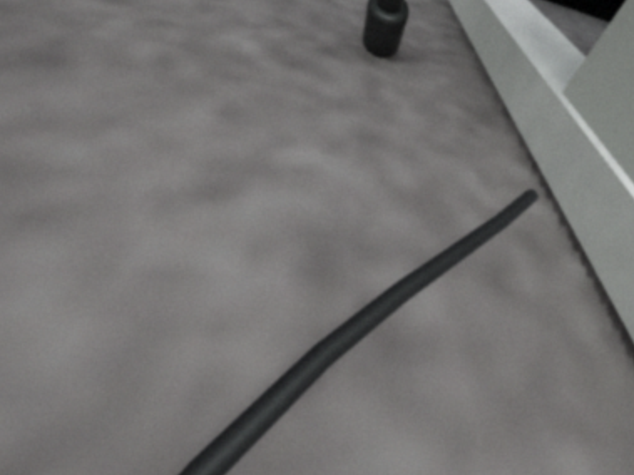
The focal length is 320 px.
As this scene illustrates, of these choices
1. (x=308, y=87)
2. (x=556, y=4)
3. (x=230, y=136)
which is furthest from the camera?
(x=556, y=4)

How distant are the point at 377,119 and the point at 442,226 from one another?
7.3cm

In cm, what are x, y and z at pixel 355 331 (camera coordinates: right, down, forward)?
(1.4, 2.5, 9.0)

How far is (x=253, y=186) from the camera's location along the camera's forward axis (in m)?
0.129

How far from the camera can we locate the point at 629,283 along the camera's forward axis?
0.302ft

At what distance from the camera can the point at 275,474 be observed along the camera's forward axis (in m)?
0.080

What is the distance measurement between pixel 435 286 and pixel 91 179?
0.385 feet

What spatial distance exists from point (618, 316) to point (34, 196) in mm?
201

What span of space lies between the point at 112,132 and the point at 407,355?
13.0cm

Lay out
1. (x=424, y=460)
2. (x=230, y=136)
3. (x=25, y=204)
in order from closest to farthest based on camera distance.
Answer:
(x=424, y=460)
(x=25, y=204)
(x=230, y=136)

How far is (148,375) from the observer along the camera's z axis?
0.302 ft

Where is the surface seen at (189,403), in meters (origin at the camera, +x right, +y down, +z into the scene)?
(-0.025, 0.037, 0.088)

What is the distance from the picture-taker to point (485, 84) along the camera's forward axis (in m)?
0.204

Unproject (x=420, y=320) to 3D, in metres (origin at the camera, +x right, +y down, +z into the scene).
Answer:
(0.036, 0.026, 0.100)

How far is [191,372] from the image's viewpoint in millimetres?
92

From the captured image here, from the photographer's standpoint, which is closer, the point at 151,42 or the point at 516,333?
the point at 516,333

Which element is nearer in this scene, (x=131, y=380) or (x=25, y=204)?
(x=131, y=380)

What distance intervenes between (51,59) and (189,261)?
0.391 ft

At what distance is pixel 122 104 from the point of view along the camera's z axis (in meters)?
0.151

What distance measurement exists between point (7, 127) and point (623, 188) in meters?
0.218

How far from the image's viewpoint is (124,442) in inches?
3.34

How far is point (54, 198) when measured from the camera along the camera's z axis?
121mm

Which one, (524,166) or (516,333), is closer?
(516,333)
